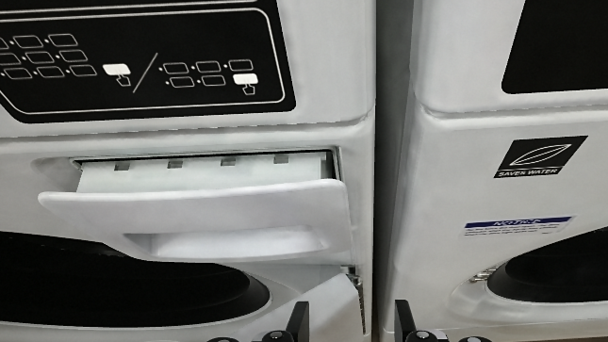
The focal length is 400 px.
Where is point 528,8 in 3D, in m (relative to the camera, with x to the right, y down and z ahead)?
(0.071, -0.051, 0.122)

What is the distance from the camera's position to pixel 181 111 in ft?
0.530

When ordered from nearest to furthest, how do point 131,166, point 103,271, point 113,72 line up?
point 113,72 → point 131,166 → point 103,271

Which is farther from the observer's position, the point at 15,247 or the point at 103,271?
the point at 103,271

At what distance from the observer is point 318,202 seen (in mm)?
186

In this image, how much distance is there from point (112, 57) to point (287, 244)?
5.50 inches

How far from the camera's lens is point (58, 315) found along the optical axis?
0.647m

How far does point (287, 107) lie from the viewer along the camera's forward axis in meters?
0.156

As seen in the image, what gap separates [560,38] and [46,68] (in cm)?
17.2

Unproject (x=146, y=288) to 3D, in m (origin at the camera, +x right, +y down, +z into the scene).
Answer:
(-0.257, 0.200, 0.709)

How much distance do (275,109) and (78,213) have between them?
111mm

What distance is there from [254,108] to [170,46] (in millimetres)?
34

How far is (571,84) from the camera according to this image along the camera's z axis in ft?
0.462

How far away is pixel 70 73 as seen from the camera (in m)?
0.152

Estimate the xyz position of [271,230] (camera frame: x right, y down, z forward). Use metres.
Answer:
(-0.018, 0.037, 0.248)

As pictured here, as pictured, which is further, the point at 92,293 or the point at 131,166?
the point at 92,293

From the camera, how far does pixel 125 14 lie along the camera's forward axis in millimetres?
134

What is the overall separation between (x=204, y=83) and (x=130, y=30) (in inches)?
1.03

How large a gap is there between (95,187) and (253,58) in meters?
0.112

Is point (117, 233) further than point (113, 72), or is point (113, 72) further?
point (117, 233)

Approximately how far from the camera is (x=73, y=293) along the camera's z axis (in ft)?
2.241

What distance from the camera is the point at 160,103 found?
15.9cm

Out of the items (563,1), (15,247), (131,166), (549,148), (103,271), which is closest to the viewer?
(563,1)
